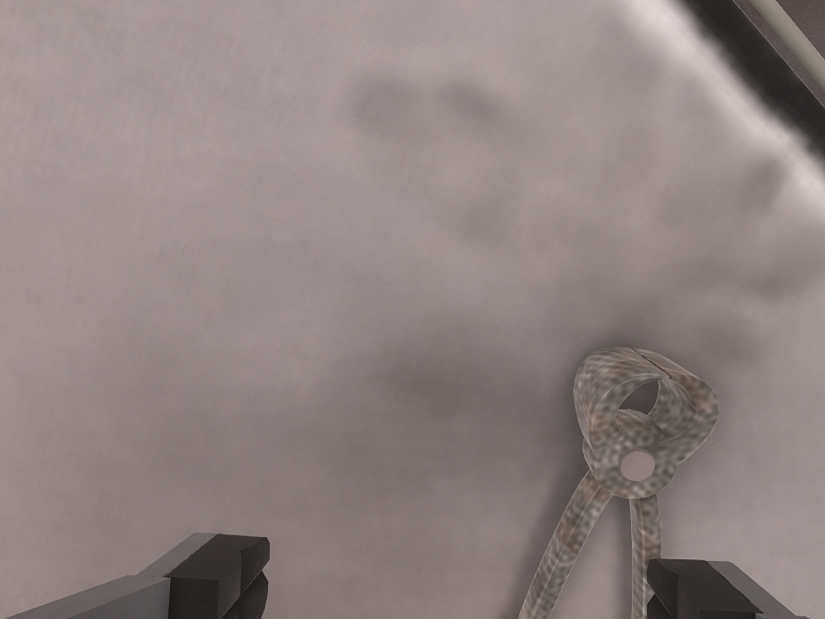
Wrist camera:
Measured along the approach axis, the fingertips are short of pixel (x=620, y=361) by 0.8 inches.
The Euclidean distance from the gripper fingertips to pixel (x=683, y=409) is 2.8 inches.
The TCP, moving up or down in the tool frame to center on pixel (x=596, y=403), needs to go 1.3 inches up.
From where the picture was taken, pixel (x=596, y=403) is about 3.8 inches away.
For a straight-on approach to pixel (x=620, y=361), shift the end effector 1.7 inches right and 1.7 inches up.
